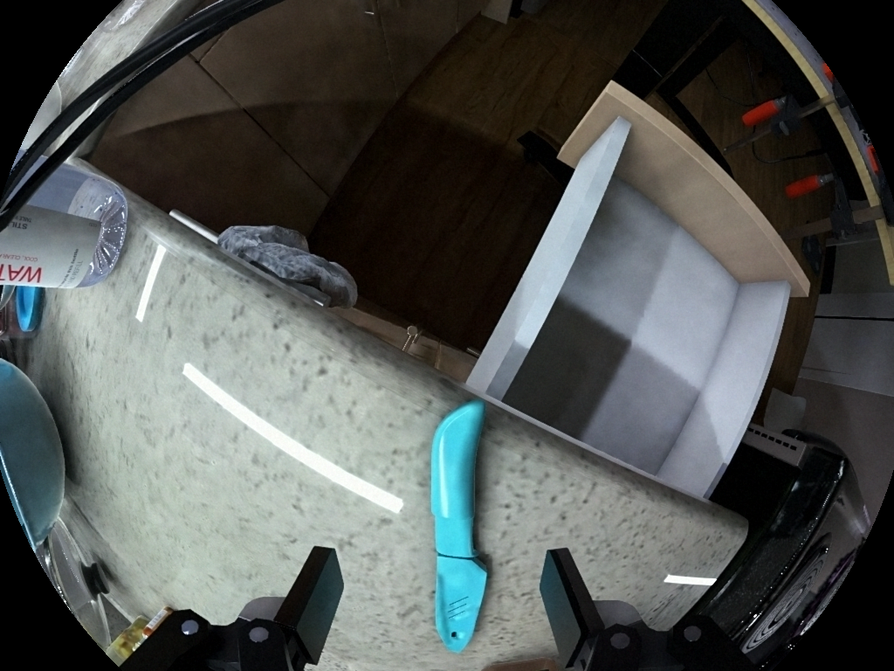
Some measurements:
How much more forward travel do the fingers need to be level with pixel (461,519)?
4.2cm

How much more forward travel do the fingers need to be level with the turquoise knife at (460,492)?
4.2cm

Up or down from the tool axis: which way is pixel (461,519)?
down

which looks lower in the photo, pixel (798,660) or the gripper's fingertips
pixel (798,660)

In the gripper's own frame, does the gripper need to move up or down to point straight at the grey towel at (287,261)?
up

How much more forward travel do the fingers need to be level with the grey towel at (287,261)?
12.7cm

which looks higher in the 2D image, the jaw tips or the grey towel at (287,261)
the grey towel at (287,261)

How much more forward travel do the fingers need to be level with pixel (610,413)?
18.7cm

